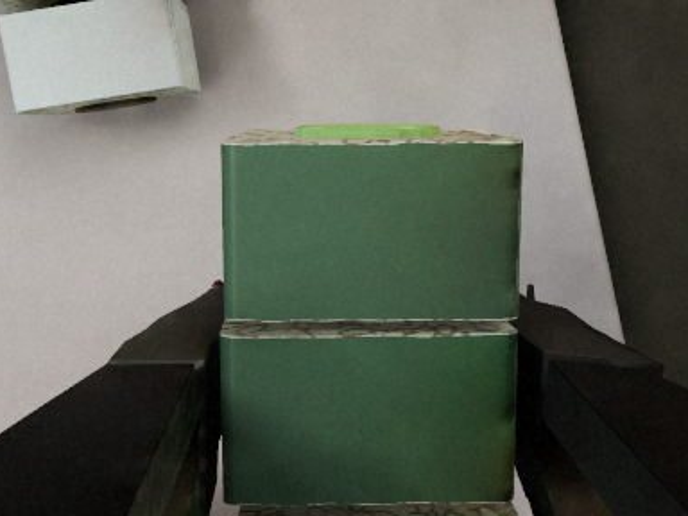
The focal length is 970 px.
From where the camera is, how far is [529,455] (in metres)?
0.132

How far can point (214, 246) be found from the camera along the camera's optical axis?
24.5 centimetres

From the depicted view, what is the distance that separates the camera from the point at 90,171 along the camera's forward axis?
0.791 feet

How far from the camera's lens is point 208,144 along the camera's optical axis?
24.2 centimetres

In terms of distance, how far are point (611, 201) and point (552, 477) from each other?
0.140 m

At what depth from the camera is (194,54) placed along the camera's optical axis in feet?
0.770

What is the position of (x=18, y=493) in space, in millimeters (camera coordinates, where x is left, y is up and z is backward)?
(30, -22, -88)

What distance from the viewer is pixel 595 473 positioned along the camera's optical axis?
110 mm

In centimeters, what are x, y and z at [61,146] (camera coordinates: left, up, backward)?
(7.0, 2.8, -24.0)

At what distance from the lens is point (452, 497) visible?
118mm

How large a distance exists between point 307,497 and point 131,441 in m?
0.028

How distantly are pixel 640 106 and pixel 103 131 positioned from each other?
13.7cm

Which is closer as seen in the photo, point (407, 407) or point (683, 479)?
point (683, 479)

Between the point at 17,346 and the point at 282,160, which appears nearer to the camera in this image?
the point at 282,160

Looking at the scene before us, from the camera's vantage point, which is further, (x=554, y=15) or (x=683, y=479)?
(x=554, y=15)

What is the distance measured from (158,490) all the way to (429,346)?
0.036m

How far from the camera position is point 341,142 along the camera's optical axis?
0.112 metres
